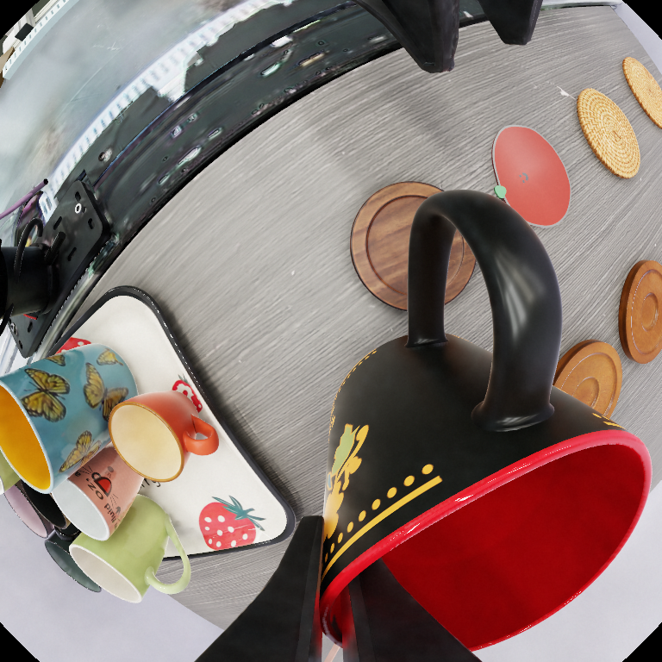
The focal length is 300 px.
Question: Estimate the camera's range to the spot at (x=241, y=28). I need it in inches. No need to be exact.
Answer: 6 in or so.

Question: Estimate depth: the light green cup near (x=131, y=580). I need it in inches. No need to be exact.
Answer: I'd say 6 in.

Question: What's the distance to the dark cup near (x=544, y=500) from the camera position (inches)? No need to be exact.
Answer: I'd estimate 4 in.

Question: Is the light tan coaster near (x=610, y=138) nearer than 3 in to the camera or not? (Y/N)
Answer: N

